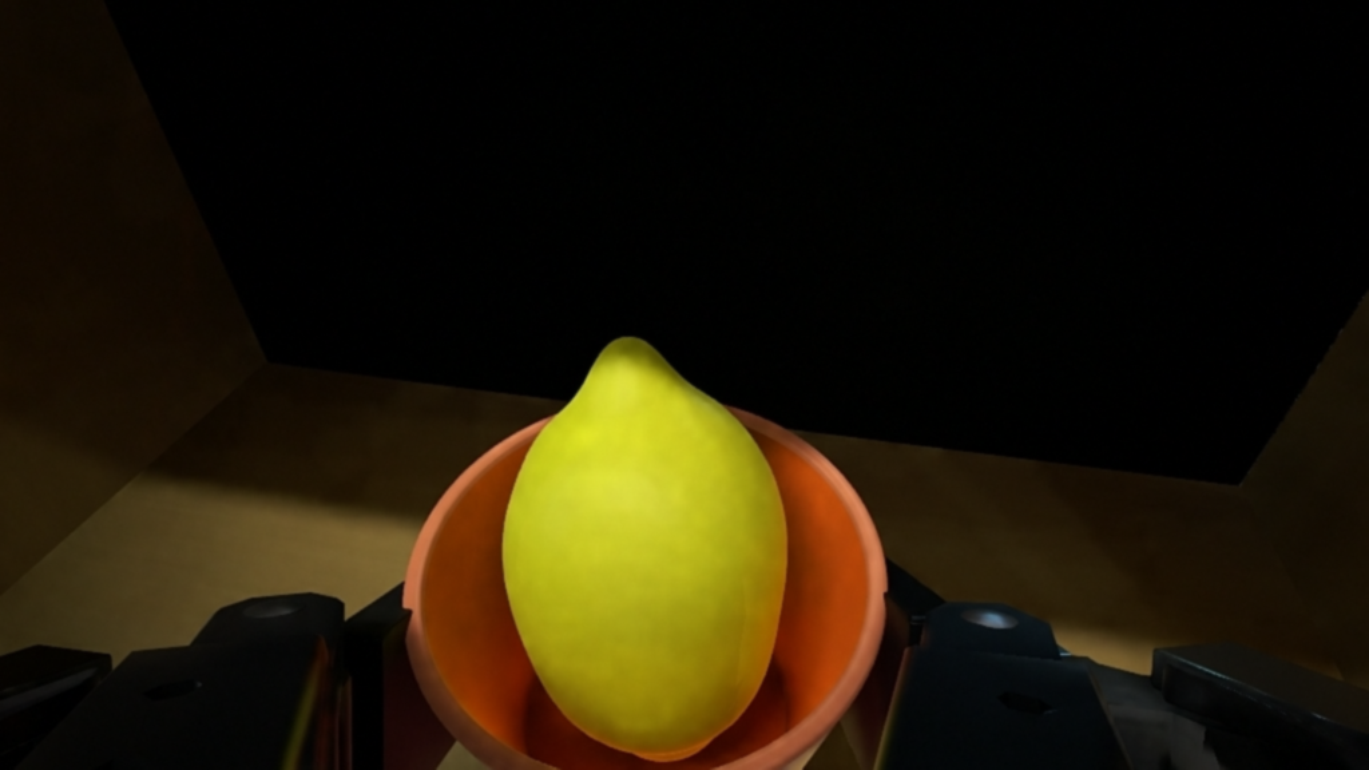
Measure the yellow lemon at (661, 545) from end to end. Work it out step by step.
Actual size ≈ 4.1 cm
Endpoints: (548, 695), (748, 431)
Size in the image = sqrt((748 - 548)^2 + (695 - 431)^2) = 331 px
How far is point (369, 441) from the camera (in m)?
0.220
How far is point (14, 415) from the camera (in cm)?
17.6
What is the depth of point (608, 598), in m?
0.080
